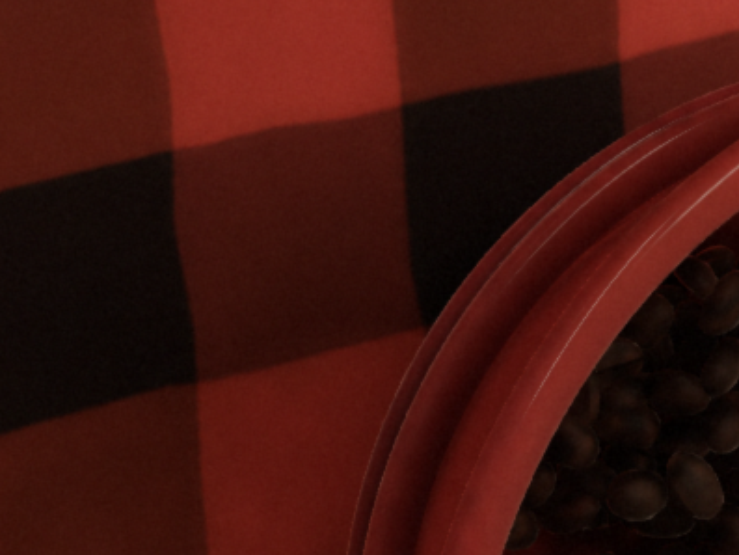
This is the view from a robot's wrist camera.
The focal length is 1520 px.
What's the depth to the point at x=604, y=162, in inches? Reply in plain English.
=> In this image, the depth of the point at x=604, y=162 is roughly 8.5 inches.
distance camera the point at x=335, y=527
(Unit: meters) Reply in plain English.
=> The point at x=335, y=527 has a depth from the camera of 0.273 meters.
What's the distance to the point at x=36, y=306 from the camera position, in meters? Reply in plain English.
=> In camera coordinates, the point at x=36, y=306 has a depth of 0.253 meters.
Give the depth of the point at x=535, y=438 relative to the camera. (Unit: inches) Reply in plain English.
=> From the lens, the point at x=535, y=438 is about 7.0 inches away.
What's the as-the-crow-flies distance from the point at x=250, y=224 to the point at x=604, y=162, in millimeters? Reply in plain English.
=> As the crow flies, the point at x=250, y=224 to the point at x=604, y=162 is 69 millimeters.
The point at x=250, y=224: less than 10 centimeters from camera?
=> nope
